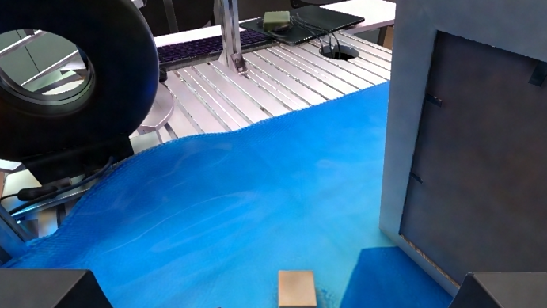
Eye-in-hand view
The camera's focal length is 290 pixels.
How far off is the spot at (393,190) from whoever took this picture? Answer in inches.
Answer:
9.7
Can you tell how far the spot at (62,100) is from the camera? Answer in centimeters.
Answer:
36.6
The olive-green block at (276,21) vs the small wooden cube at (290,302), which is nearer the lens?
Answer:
small wooden cube
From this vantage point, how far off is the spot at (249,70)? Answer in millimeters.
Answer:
641
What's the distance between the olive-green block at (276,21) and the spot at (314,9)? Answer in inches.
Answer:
11.1
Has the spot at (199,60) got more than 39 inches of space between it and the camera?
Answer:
Nope
